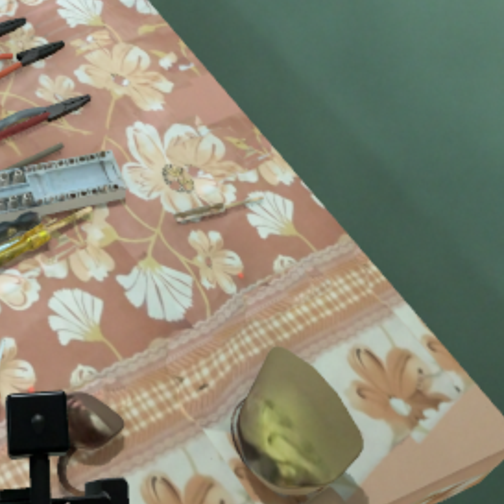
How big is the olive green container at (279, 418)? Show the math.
Real size ~ 12.4 cm
Edges: (251, 387), (339, 476)
Size in pixels = sqrt((339 - 251)**2 + (476 - 387)**2) = 125 px
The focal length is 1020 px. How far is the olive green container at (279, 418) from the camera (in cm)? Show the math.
Depth = focal length * real size / size in pixels = 1020 * 12.4 / 125 = 101.2 cm
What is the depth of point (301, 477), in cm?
97.4
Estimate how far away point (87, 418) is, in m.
1.01
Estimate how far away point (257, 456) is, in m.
1.00
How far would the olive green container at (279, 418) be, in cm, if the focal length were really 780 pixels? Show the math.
Depth = focal length * real size / size in pixels = 780 * 12.4 / 125 = 77.4 cm
